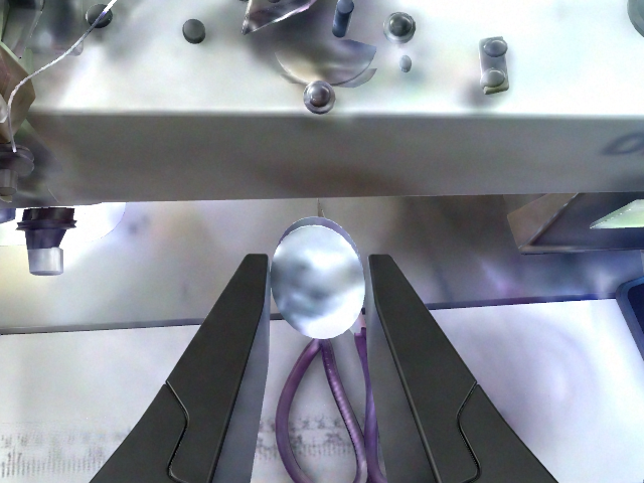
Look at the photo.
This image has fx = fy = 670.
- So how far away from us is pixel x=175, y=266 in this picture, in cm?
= 44.9
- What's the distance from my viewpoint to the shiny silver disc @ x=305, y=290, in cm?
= 12.3
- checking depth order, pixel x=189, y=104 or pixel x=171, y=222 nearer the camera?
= pixel x=189, y=104
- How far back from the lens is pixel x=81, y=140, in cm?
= 25.2
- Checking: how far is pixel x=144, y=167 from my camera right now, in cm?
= 27.2
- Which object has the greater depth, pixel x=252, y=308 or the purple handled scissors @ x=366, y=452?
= purple handled scissors @ x=366, y=452
